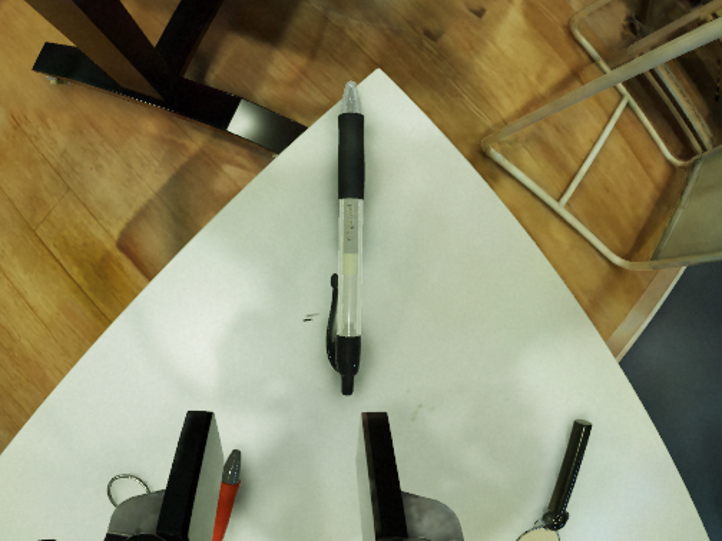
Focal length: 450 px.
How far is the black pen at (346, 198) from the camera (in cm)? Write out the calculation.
True span ≈ 14.4 cm
Edges: (343, 398), (348, 81)
Apparent span = sqrt((348 - 343)^2 + (398 - 81)^2) = 317 px
Distance = focal length * true span / apparent span = 450 * 14.4 / 317 = 20.4 cm
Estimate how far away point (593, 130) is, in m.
0.930
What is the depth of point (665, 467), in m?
0.220
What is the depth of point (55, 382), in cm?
94.5
